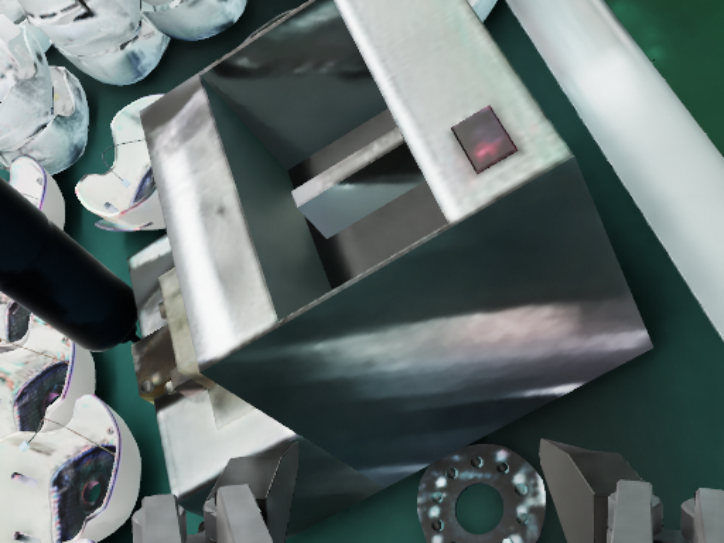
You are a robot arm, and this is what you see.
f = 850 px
Input: What's nearer the camera in this picture, the surface at (79,383) or the grey metallic machine near (358,174)?
Output: Pretty sure it's the grey metallic machine near (358,174).
Input: Who's farther from the camera here, the surface at (389,232) or the surface at (611,465)?
Output: The surface at (389,232) sits farther back.
Input: Which is the closer of the two, the surface at (352,399) or the surface at (92,473)?
Output: Going with the surface at (352,399).
Input: what is the distance from camera to the surface at (122,40) minus the distance to the surface at (453,26)
Output: The surface at (122,40) is 28.7cm farther back.
Input: What's the as-the-crow-flies distance from the grey metallic machine near (358,174) to the surface at (122,40)?
Output: 33.3cm or so.
